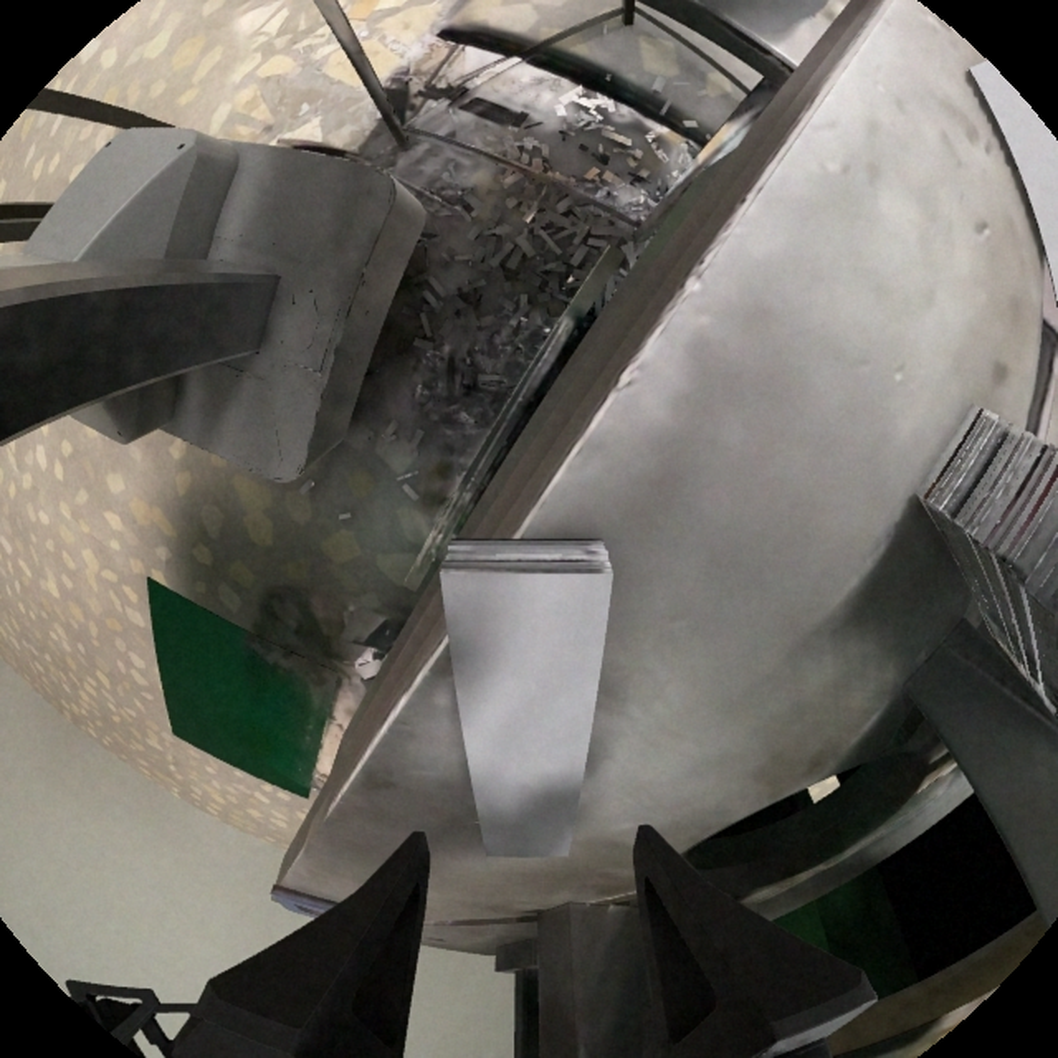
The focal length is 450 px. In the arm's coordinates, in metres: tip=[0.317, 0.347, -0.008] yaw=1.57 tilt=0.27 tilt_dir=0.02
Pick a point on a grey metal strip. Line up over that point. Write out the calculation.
Grey metal strip: at (529, 549)
Where the gripper would land: (530, 770)
Gap right in the image ≈ 0.000 m
Gap up in the image ≈ 0.073 m
Image right, in the arm's axes = (cos(yaw), sin(yaw)) = (cos(1.57), sin(1.57)) = (0.001, 1.000)
Image up, in the arm's axes = (-sin(yaw), cos(yaw)) = (-1.000, 0.001)
Move = gap right × image right + gap up × image up = 0.000 × (0.001, 1.000) + 0.073 × (-1.000, 0.001) = (-0.073, 0.000) m
New position = tip + move = (0.317, 0.347) + (-0.073, 0.000) = (0.244, 0.347) m
Distance to move = √((-0.073)² + 0.000²) = 0.073 m
Lined up to begin with (within 0.02 m)? 0.073 ≥ 0.02, so no
